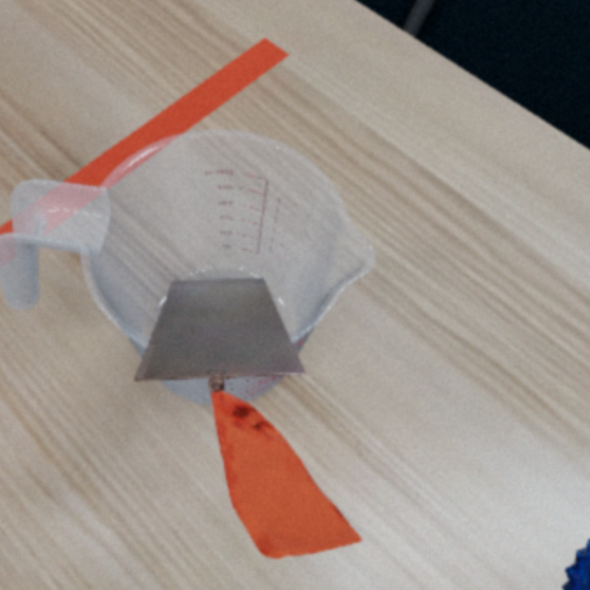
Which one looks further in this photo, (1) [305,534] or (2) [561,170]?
(2) [561,170]

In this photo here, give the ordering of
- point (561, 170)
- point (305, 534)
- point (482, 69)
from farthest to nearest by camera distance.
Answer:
1. point (482, 69)
2. point (561, 170)
3. point (305, 534)

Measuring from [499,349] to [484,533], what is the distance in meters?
0.082

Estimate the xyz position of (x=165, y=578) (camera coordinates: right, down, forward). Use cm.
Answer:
(-5.2, 11.2, 25.8)

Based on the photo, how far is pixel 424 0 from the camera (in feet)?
2.153

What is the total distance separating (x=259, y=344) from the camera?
19.9 centimetres

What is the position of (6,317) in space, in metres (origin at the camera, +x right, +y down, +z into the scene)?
(-0.137, 0.011, 0.300)

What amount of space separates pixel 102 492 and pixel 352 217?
17.8cm

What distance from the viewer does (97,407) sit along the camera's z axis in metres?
0.285

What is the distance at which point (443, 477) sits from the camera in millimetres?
287

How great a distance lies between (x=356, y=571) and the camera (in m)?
0.266

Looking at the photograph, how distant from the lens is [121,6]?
15.66 inches

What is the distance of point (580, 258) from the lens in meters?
0.341

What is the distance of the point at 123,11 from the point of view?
0.396 metres

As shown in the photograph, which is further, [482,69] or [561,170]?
[482,69]

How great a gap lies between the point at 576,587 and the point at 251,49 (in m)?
0.363

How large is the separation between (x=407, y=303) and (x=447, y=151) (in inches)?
3.80
